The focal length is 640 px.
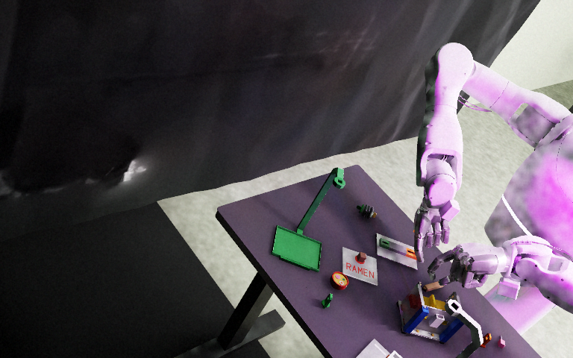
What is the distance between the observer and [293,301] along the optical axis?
1.545 meters

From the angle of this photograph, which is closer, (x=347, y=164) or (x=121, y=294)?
(x=121, y=294)

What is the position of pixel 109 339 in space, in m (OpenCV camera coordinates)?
(-0.590, 0.535, 2.130)

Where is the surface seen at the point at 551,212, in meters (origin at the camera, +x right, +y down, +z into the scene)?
(0.654, 0.084, 1.578)

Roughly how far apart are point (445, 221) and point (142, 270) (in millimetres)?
1205

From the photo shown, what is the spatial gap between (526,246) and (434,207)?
0.262 meters

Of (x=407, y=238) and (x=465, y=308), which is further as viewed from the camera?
(x=407, y=238)

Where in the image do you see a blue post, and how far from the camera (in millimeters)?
(422, 313), 1554 millimeters

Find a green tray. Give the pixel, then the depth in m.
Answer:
(310,252), 1.685 m

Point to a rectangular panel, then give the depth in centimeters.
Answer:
(401, 254), 182.0 centimeters

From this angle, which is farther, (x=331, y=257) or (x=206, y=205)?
(x=206, y=205)

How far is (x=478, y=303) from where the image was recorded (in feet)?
5.967

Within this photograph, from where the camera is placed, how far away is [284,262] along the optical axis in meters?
1.628

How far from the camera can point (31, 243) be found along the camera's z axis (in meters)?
2.276

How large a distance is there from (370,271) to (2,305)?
1.203 metres

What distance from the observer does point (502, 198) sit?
1.710 meters

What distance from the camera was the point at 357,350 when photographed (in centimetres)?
151.5

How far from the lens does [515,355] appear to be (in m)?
1.724

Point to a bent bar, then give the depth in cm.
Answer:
(453, 306), 132.7 cm

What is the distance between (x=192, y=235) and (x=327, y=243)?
1003 millimetres

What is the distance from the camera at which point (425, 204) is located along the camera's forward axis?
5.484ft

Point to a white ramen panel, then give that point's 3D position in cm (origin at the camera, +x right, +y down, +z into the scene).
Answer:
[348,262], at (16.7, 22.5, 171.7)
